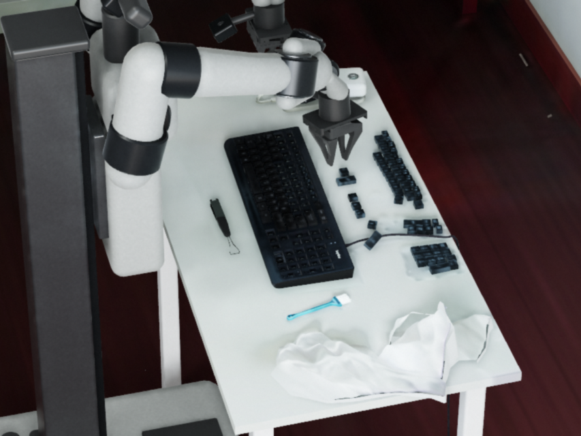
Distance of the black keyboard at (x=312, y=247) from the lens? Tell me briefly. About 13.6 feet.
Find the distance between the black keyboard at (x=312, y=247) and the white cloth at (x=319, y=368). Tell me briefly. Somewhere around 1.0 feet.
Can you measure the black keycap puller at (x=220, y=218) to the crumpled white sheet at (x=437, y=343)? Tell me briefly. Best guess: 1.7 feet.
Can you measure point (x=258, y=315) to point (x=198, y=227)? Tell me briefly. Straight line: 0.9 feet.
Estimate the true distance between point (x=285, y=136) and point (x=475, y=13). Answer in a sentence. I'd say 5.9 feet.
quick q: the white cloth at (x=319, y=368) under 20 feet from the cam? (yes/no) yes
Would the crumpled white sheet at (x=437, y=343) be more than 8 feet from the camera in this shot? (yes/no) yes
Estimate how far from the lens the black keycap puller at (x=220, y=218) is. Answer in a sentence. Its depth is about 13.8 feet.
